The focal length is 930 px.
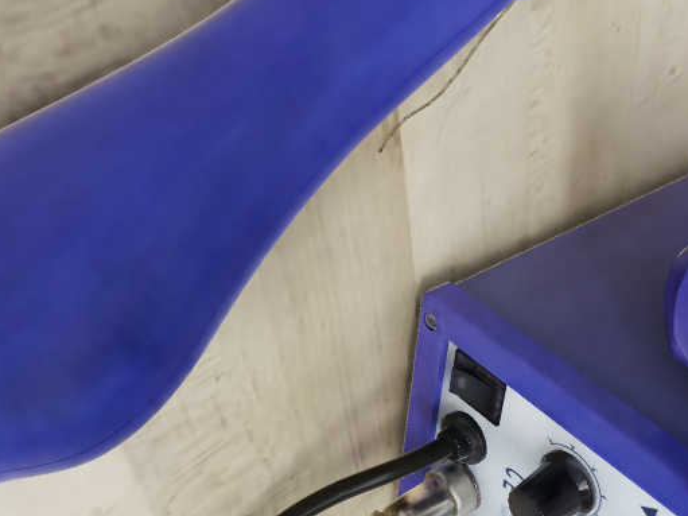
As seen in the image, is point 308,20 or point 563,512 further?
point 563,512

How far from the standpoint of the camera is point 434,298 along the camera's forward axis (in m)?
0.26

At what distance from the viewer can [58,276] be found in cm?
13.1

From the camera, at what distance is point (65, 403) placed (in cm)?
12.9

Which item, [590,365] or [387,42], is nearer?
[387,42]

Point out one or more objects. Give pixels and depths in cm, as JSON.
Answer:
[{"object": "metal cable connector", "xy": [420, 515], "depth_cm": 26.5}]

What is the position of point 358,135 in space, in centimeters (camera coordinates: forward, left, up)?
(16.1, -0.3, 2.1)

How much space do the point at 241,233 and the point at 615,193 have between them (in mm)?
202

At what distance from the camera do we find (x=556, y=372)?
233mm

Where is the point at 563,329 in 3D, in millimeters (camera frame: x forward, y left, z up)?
(250, -59, -19)

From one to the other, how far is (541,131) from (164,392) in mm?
163

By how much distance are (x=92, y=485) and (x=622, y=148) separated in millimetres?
193

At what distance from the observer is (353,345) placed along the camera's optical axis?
262 millimetres

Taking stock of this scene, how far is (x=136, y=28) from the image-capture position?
0.555 ft

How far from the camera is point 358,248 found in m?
0.24

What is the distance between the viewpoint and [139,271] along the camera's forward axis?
0.13 metres

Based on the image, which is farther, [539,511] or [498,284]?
[498,284]
